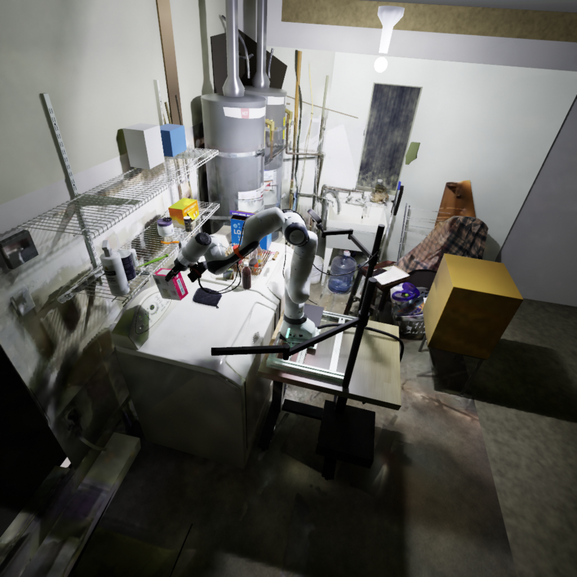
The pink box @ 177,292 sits 1.67 m from the camera.
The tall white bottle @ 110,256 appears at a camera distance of 1.46 m.
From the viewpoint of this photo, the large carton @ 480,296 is 2.20 m away.
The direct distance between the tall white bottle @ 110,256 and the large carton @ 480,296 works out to 2.17 m.
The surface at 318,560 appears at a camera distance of 1.79 m.
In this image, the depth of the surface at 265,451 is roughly 2.26 m.
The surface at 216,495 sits 2.02 m from the camera.
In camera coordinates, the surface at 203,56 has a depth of 2.57 m.
